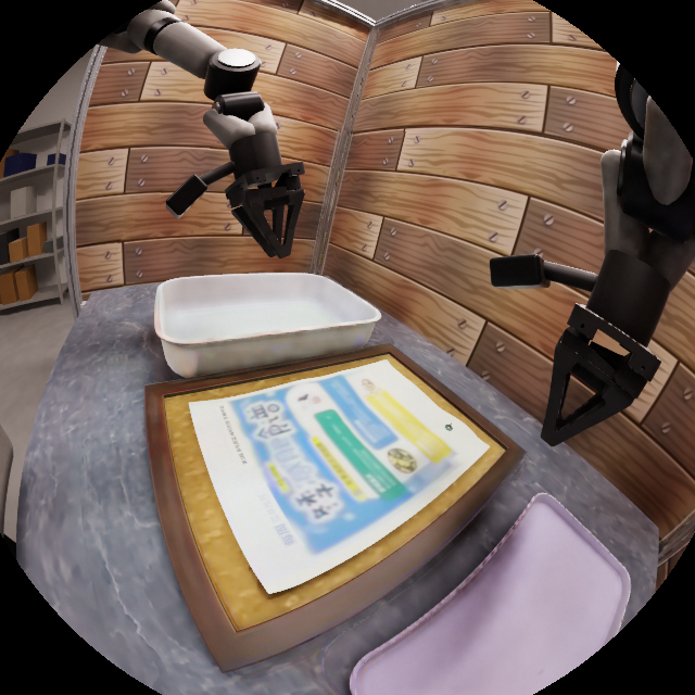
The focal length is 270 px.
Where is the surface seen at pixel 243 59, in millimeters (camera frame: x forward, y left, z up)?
(166, 119, 330)

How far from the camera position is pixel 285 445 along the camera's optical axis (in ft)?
0.823

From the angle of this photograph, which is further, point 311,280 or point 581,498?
point 311,280

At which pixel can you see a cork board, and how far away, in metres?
(205, 584), 0.115 metres

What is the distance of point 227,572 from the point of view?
0.132 metres

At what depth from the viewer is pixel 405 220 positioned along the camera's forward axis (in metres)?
0.590

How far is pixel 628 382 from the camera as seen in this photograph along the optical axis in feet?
0.312

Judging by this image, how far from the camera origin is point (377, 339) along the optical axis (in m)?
0.541

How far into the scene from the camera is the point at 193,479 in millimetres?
191

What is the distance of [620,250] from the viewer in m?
0.100

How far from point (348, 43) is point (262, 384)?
1.026 m

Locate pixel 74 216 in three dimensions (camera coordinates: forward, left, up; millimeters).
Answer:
(369, 681, 326)

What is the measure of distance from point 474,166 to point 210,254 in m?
0.708

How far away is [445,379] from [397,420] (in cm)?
18.5

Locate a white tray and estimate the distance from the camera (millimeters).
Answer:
[252, 324], 470 millimeters

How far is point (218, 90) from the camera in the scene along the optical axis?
0.190m

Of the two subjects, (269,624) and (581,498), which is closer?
(269,624)

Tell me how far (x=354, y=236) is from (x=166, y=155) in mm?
584

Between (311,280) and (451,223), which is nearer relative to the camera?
(451,223)
